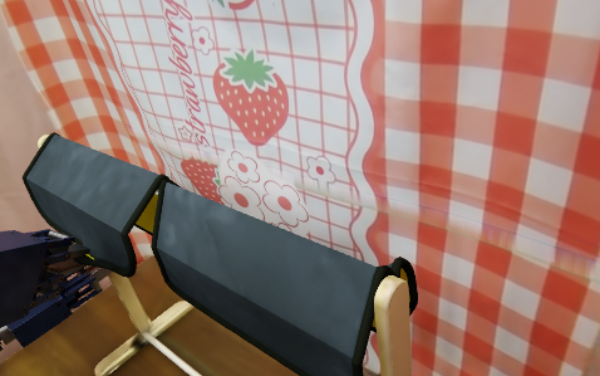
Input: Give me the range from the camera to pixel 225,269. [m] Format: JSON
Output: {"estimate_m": 0.445}
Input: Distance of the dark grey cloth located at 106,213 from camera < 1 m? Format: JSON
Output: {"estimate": true}
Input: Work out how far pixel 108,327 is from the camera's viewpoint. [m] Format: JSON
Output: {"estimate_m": 0.987}
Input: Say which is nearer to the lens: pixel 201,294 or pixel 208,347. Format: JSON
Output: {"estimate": "pixel 201,294"}
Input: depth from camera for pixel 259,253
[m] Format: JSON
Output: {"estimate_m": 0.417}
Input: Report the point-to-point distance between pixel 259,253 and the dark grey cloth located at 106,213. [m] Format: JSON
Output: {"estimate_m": 0.227}
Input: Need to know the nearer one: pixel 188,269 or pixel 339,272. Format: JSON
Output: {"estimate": "pixel 339,272"}
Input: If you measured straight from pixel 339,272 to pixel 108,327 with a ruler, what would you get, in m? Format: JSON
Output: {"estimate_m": 0.796}
